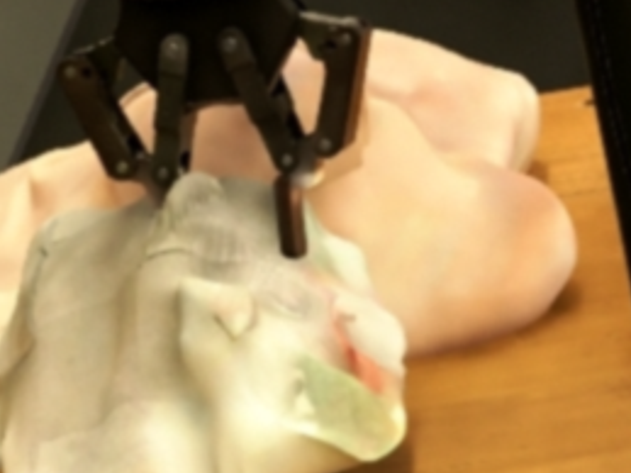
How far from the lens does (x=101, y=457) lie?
10.467 ft

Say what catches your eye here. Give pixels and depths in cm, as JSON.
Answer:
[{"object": "white cloth", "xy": [244, 379], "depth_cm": 315.5}]

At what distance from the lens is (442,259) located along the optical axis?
3.308m

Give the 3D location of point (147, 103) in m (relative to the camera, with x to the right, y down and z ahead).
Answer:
(-0.077, -0.061, 3.356)

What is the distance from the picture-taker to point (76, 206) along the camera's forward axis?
3.380m

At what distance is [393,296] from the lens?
3.305m

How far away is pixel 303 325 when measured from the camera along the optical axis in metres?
3.182

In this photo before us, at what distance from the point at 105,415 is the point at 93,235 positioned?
0.308 feet

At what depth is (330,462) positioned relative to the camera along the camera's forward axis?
3141 mm

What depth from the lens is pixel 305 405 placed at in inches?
123.79

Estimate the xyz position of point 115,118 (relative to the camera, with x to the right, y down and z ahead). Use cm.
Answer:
(-8.7, -5.2, 322.4)

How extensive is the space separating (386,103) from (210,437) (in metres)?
0.251

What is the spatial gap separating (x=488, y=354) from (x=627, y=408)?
10.6 centimetres

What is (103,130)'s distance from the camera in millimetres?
3214
